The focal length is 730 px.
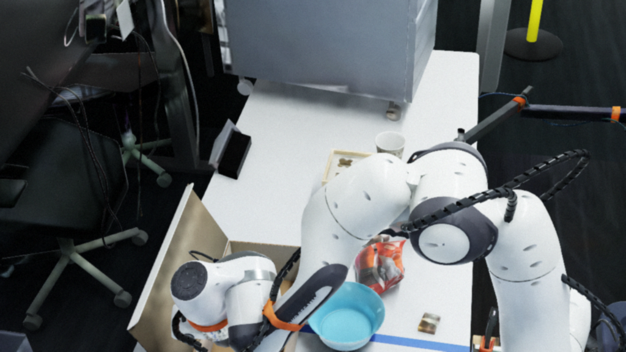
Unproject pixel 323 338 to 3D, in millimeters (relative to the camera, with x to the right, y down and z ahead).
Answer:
(23, 367, 1652)

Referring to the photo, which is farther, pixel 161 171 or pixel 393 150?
pixel 161 171

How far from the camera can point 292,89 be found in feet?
8.196

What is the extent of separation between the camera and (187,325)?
1324mm

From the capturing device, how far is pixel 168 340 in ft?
4.811

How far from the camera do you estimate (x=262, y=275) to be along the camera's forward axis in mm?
1231

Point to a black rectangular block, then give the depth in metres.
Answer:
[225, 147], 2.212 metres

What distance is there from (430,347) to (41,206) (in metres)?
1.392

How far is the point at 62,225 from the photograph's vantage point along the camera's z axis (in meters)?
2.315

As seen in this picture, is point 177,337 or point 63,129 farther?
point 63,129

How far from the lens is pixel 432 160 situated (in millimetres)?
1082

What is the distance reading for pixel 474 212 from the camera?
0.989m

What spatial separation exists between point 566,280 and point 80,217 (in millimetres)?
1683

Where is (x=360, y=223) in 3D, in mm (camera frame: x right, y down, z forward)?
(70, 70, 1069)

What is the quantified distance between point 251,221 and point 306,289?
90.4 cm

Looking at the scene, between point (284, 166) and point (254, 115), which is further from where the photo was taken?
point (254, 115)

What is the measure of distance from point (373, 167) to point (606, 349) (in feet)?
2.167

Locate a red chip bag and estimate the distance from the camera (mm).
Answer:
(379,270), 1761 mm

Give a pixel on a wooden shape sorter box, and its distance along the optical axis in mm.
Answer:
(327, 168), 1942 mm

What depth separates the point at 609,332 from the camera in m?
1.407
